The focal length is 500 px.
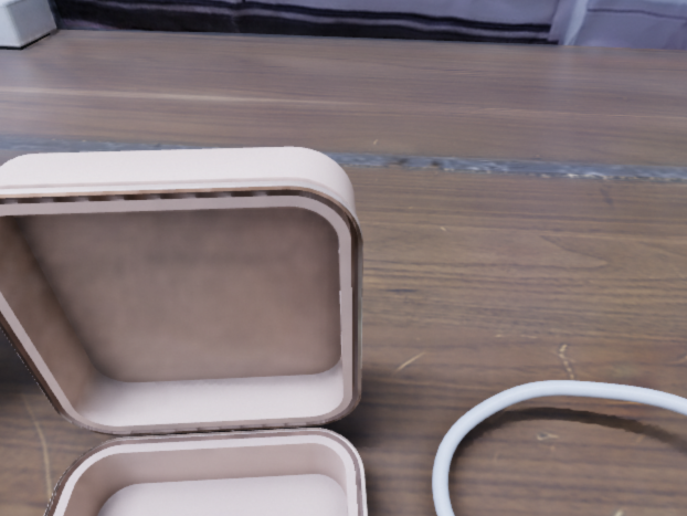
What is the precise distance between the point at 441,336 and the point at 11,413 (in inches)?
7.51

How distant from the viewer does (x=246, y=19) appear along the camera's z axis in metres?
0.585

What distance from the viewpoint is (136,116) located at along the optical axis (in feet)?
1.412

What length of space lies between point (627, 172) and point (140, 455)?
1.147 ft

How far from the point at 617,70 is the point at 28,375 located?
55.3 cm

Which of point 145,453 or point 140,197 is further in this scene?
point 145,453

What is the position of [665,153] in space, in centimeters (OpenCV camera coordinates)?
(24.2, -7.9, 37.4)

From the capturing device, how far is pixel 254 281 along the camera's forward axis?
156 millimetres

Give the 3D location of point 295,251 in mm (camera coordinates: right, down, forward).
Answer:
(-14, -2, 150)

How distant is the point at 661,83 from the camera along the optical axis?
47.5 cm

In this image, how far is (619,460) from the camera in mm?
193

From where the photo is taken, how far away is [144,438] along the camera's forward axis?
6.95 inches

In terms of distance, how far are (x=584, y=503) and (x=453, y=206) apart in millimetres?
190

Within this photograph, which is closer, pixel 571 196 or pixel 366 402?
pixel 366 402

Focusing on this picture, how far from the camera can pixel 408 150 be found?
38.1cm

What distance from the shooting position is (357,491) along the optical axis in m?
0.164

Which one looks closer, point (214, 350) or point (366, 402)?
point (214, 350)

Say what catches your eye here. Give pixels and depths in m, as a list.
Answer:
- light pink box [152,322]: 0.166 m
- white box [4,24]: 0.541 m
